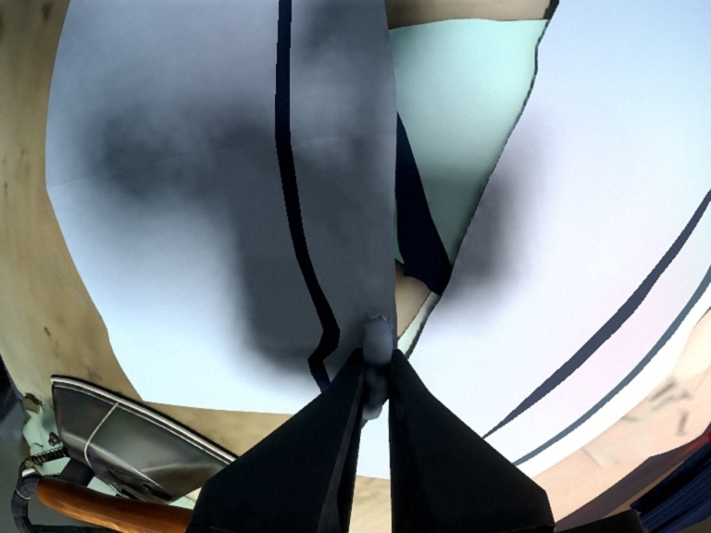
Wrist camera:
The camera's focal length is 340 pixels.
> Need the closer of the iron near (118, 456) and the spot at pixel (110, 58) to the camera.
the spot at pixel (110, 58)
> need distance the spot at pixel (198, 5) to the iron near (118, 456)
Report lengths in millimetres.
284 millimetres
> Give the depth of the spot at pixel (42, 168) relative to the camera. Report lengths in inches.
5.3 inches
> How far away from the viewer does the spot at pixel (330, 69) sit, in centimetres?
7.9 centimetres
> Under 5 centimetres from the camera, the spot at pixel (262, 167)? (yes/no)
no
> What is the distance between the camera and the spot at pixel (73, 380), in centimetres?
21.5 centimetres
